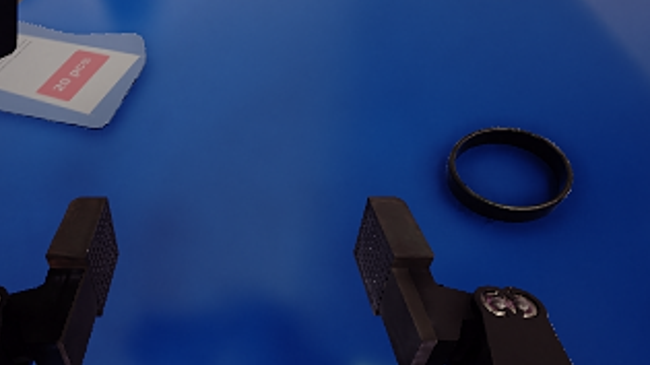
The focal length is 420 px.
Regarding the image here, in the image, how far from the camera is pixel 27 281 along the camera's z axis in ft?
0.530

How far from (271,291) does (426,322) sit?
0.094m

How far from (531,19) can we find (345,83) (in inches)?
3.86

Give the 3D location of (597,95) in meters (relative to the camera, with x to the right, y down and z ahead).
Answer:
(0.106, -0.037, 0.212)

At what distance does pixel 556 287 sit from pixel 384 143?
0.081 metres

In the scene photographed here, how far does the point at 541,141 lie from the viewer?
0.188 m

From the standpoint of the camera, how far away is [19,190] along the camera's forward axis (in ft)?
0.625

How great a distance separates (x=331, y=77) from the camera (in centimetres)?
22.8

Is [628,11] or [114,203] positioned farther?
[628,11]

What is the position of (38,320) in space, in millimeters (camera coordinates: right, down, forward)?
(-49, 23, 61)

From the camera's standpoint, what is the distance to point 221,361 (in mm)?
146

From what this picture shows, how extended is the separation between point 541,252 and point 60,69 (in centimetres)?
27.8

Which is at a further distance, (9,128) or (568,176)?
(9,128)

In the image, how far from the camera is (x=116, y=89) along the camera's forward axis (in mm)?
229

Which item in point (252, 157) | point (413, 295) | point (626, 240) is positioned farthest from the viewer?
point (252, 157)

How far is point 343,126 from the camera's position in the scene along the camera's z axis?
0.208m

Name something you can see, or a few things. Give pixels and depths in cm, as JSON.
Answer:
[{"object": "black ring", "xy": [467, 194], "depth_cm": 17.5}]

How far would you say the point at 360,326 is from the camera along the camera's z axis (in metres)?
0.154
